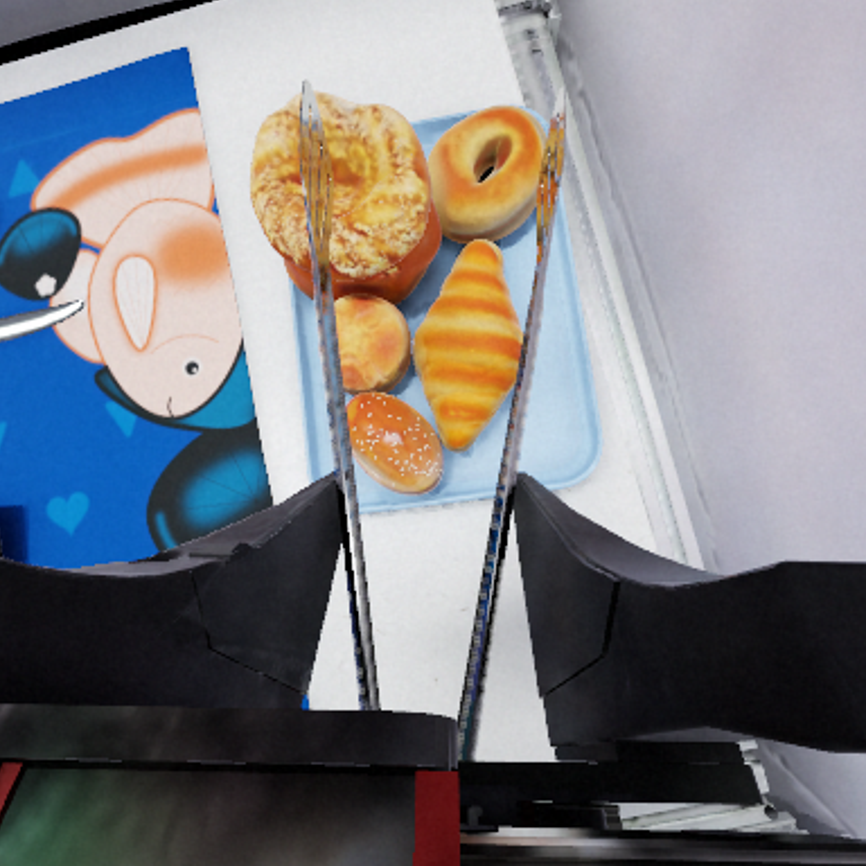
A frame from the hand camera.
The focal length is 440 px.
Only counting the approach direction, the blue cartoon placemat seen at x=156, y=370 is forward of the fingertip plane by 19 centimeters.
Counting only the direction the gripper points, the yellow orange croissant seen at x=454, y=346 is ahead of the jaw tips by 16 centimeters.
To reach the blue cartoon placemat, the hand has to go left.
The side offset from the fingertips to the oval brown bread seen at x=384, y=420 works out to 3 centimeters to the left.
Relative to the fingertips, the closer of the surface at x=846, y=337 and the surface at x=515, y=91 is the surface at x=846, y=337.
